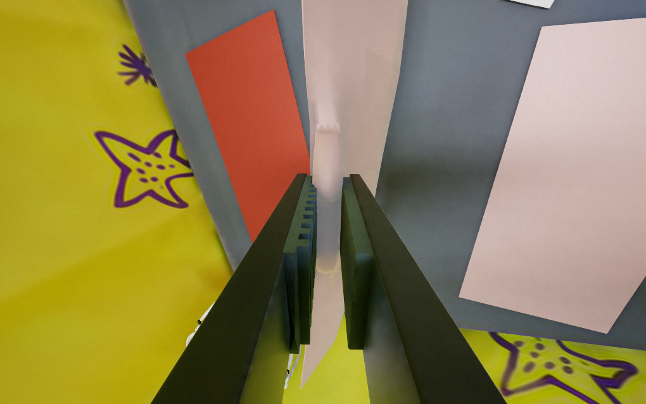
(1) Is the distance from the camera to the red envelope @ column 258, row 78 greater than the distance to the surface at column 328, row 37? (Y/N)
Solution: Y
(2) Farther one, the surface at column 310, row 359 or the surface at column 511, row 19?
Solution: The surface at column 511, row 19
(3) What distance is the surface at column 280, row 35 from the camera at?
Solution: Roughly 19.6 centimetres
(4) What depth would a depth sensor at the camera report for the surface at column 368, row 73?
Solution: Roughly 9.6 centimetres
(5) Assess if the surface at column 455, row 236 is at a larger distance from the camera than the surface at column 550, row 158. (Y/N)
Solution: Y
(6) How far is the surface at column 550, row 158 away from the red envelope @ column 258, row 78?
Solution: Roughly 24.2 centimetres
